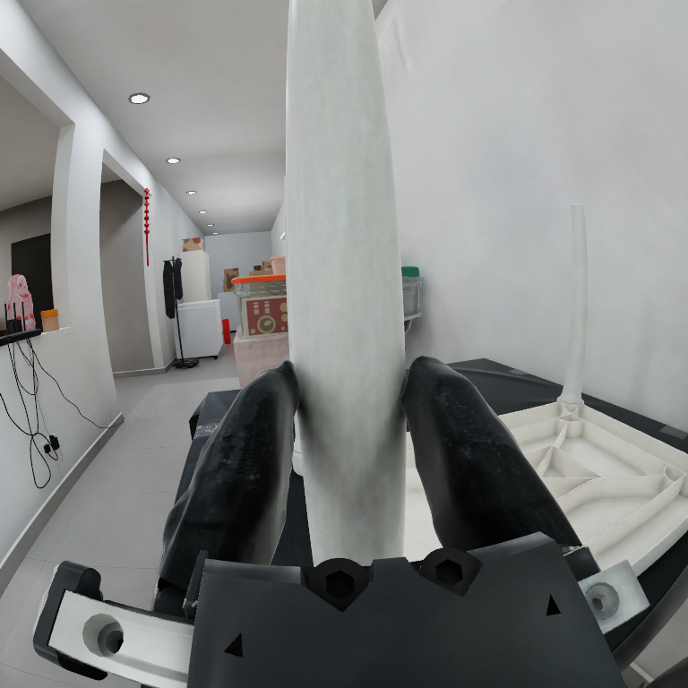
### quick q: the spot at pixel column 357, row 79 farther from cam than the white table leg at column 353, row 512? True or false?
false

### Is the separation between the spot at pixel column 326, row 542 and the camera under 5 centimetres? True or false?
false

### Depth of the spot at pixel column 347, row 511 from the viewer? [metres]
0.095 metres

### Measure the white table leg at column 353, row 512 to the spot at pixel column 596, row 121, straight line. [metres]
0.942 metres

